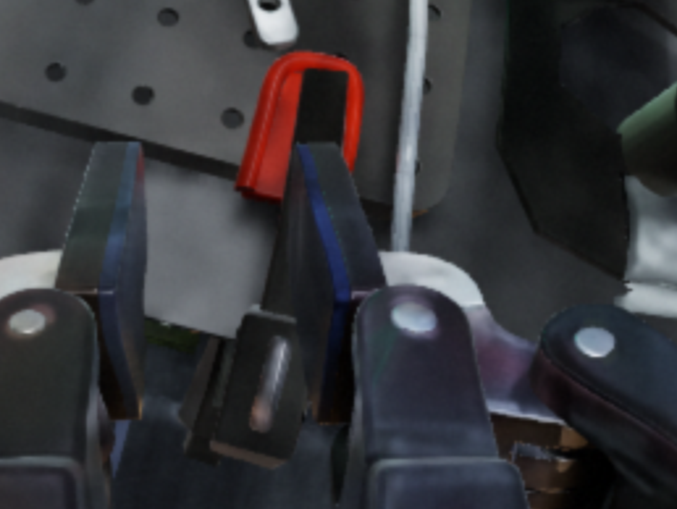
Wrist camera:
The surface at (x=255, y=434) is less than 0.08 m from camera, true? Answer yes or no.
No
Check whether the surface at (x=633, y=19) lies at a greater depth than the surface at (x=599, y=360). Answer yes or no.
Yes
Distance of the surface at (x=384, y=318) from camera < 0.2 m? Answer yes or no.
Yes
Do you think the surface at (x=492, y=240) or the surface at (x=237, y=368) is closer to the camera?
The surface at (x=237, y=368)
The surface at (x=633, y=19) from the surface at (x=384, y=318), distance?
0.226 m
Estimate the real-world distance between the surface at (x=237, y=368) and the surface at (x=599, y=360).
0.096 m
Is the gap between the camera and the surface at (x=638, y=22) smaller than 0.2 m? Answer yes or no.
No
